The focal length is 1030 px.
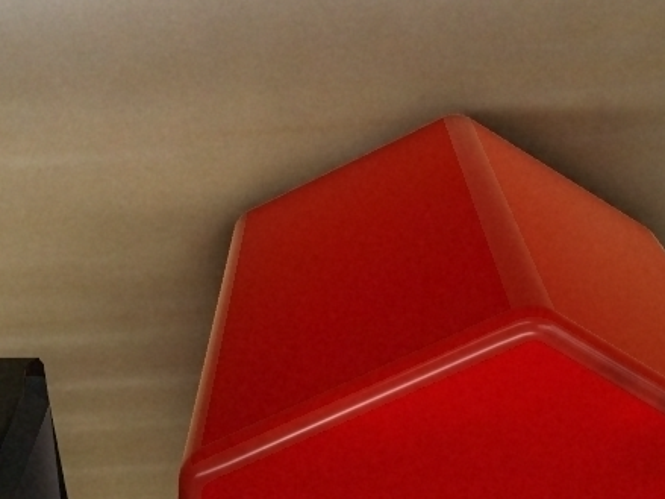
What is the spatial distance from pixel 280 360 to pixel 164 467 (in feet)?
0.153

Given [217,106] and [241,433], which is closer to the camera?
[241,433]

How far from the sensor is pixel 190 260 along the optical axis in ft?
0.312

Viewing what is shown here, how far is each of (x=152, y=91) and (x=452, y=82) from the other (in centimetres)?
2.6

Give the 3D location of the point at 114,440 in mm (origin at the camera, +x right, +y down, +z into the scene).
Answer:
(-22, 19, 102)

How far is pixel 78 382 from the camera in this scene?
0.100m

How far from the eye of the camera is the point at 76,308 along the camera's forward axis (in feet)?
0.318

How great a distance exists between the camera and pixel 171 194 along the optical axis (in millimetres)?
93

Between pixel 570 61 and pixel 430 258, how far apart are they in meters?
0.032

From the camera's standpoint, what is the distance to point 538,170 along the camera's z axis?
0.086m

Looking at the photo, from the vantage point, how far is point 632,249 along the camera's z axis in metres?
0.080

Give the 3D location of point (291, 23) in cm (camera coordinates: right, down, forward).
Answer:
(-0.3, -1.9, 8.7)

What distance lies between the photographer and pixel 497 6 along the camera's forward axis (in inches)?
3.41

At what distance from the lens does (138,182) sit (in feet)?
0.302

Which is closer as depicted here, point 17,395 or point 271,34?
point 17,395

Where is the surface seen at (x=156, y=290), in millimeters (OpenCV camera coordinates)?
(-17, 4, 96)

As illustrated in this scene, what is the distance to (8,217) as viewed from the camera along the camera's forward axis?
0.093 meters

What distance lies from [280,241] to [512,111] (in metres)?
0.025
